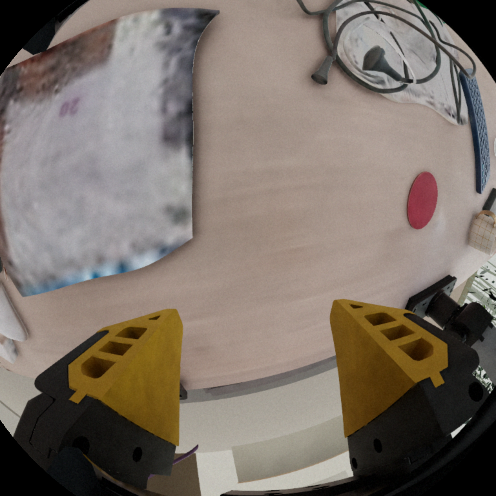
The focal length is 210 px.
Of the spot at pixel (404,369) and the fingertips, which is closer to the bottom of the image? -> the spot at pixel (404,369)
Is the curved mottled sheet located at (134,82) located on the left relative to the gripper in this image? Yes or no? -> yes
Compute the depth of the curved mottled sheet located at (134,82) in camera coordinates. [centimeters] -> 10.6
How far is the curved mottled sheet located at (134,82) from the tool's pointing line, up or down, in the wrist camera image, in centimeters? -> up by 13.0
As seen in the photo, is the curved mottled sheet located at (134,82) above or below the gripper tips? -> above
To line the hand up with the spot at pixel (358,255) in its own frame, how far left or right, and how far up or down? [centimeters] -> right by 13.3 and down by 5.0
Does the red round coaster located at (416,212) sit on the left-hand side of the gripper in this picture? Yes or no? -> no
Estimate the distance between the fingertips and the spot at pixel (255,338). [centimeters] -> 18.8
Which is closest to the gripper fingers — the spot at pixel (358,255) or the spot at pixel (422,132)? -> spot at pixel (358,255)
